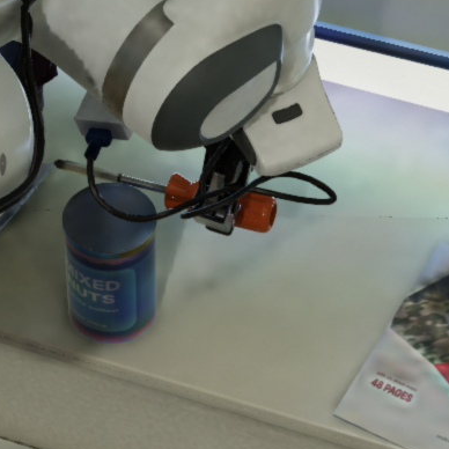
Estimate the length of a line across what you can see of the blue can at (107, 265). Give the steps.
Actual size ≈ 7.1 cm
Opposite edges: (65, 265), (155, 265)
Size in the image = 155 − 65 = 90 px
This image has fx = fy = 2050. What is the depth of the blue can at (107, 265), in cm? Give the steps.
Distance = focal length × actual size / size in the image = 2050 × 7.1 / 90 = 161.7 cm
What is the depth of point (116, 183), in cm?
161.3
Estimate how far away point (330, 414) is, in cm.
162.9
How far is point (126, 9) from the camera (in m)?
1.300
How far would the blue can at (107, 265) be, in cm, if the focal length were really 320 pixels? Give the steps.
Distance = focal length × actual size / size in the image = 320 × 7.1 / 90 = 25.2 cm
